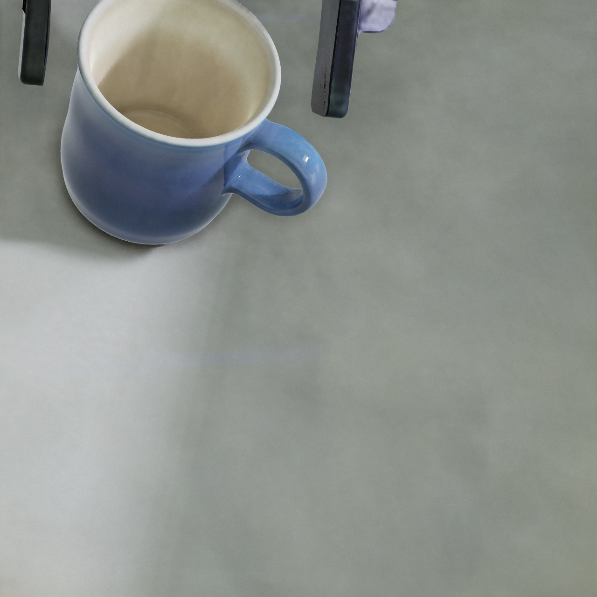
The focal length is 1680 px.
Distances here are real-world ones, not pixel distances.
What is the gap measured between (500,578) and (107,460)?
0.13 m

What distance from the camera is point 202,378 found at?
53.1 centimetres

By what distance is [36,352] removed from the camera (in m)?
0.52

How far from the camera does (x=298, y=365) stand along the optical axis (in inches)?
21.33

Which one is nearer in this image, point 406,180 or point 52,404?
point 52,404

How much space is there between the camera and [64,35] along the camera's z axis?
1.915 ft

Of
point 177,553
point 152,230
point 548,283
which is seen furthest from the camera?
point 548,283

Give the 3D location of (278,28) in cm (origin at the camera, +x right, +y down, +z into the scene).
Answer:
(-0.7, -9.8, 60.9)

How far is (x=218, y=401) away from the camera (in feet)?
1.73

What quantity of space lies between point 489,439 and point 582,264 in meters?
0.08

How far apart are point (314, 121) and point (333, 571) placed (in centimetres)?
16.7

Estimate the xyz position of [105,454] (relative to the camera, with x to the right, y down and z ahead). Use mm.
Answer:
(-59, 47, 510)

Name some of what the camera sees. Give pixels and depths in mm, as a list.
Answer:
- blue mug (137, 180): 511 mm

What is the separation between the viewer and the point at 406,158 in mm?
594

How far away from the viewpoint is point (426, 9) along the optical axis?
2.071 feet

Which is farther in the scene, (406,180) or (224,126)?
(406,180)

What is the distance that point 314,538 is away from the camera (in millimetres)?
513

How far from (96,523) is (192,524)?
1.14 inches
